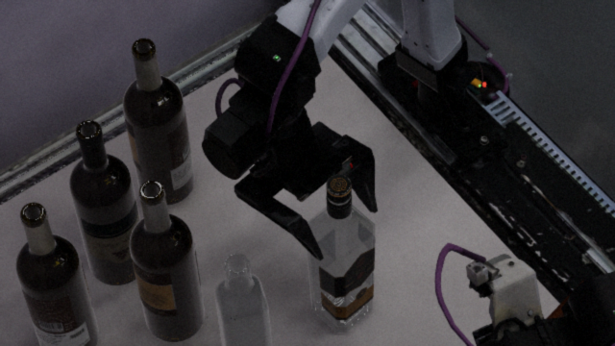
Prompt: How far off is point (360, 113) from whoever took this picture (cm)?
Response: 238

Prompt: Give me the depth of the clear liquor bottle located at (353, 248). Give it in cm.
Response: 204

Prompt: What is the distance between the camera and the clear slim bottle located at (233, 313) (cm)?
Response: 200

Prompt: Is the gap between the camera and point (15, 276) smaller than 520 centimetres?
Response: yes

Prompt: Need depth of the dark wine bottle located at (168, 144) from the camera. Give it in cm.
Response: 220

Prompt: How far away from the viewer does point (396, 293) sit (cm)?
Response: 223

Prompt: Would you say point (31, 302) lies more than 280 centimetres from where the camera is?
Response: no

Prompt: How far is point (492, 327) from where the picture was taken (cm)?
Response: 181

